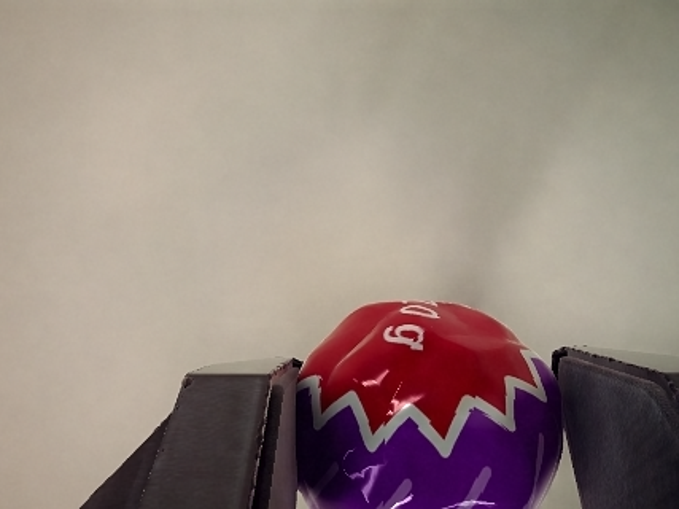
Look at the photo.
Please report the distance between the lens and pixel (382, 134). (in centimetres)
Roughly 12.9 centimeters.
Give the 3D distance separating pixel (302, 422) and pixel (426, 304). (in centimetres)
roughly 1.7 centimeters
Which is farther from the spot the photo was taken from, pixel (267, 72) or pixel (253, 398)?
pixel (267, 72)
Depth estimate for pixel (294, 309), please. (in centimetres)
About 13.0 centimeters.
I want to know how far pixel (302, 422) is from the camera. (in centimetres)
Approximately 8.6 centimeters.
How far does the camera sit from pixel (471, 379), in centimetres?
Looks like 8.2 centimeters.
Find out if pixel (426, 304) is farther than 4 centimeters from the camera
Yes or no?
yes
